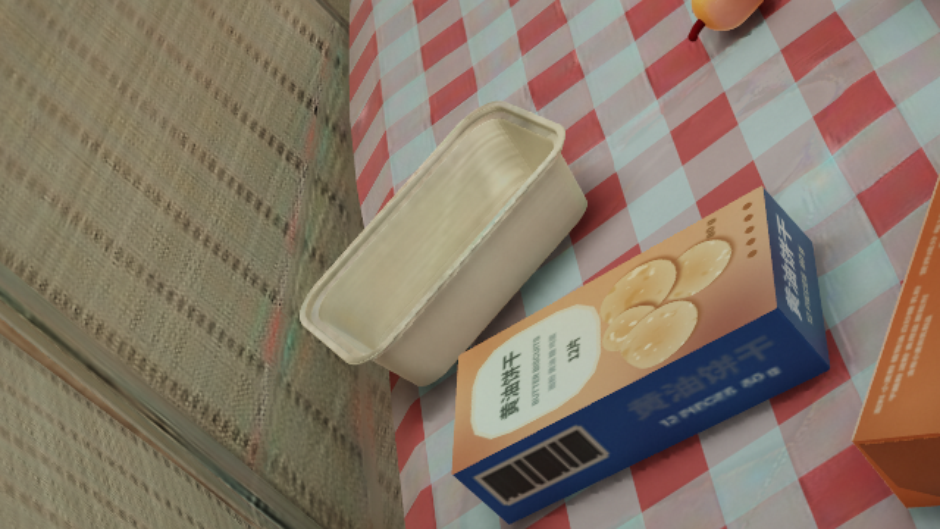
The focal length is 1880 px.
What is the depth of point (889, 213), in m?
0.918
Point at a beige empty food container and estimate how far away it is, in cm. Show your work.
Position in the image: (526, 188)
Edges: (349, 364), (559, 124)
Size in the image = sqrt((559 - 349)^2 + (364 - 124)^2) = 319 px
Physical size ≈ 18.3 cm
Depth = focal length * physical size / size in the image = 1880 * 18.3 / 319 = 107.8 cm
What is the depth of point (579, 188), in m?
1.093
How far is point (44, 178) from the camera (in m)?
1.298
